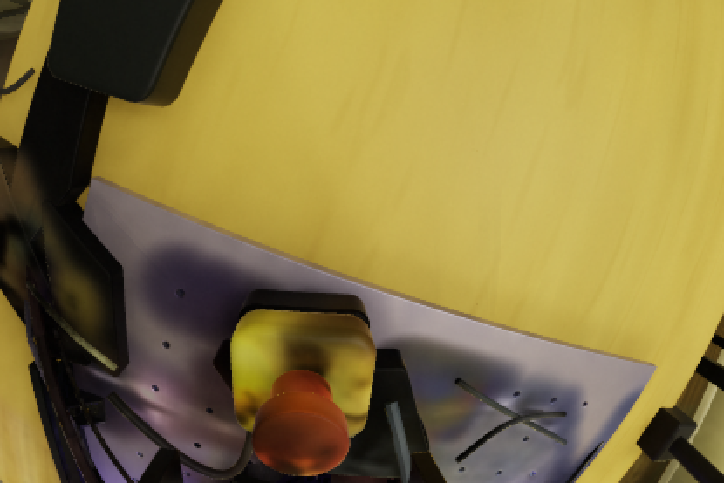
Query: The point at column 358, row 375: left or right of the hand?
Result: right
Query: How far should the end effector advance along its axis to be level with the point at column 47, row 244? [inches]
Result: about 2.5 in
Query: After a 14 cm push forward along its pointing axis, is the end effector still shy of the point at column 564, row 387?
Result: no
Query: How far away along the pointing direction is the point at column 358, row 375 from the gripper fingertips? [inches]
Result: about 1.5 in
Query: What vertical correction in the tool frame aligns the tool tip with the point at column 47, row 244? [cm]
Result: 7.8 cm up
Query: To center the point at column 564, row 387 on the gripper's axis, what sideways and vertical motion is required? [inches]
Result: 7.8 in right / 1.5 in down
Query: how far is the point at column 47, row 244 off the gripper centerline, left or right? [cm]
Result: 15.5 cm left
